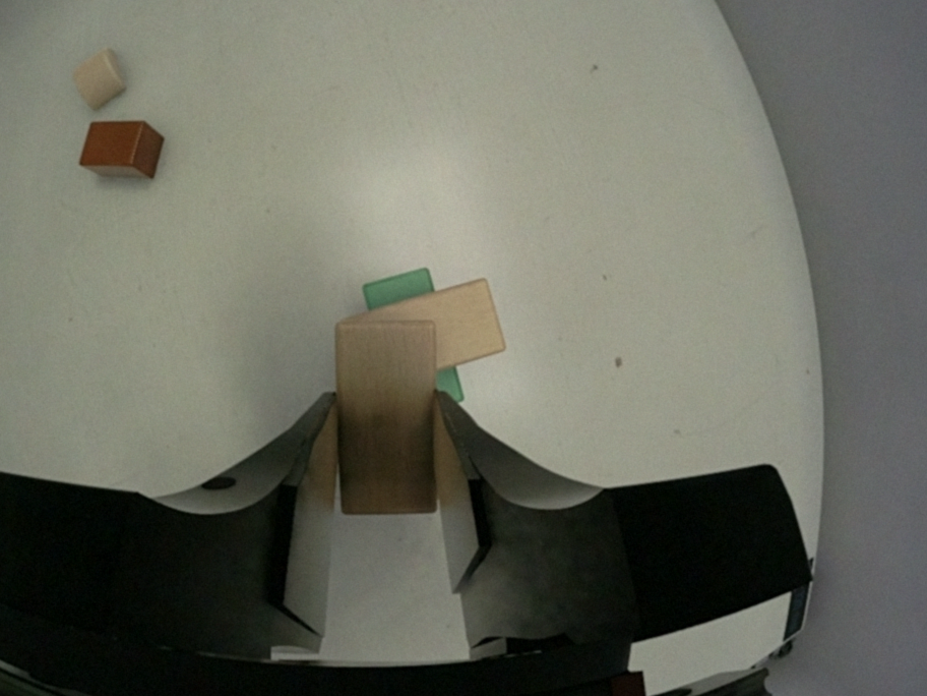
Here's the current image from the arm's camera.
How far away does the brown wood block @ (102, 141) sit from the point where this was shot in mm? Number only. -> 217
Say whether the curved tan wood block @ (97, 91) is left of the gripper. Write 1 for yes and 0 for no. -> 1
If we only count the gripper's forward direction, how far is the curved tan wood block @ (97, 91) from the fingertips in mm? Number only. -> 216
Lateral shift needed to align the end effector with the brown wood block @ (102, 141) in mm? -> 179 left
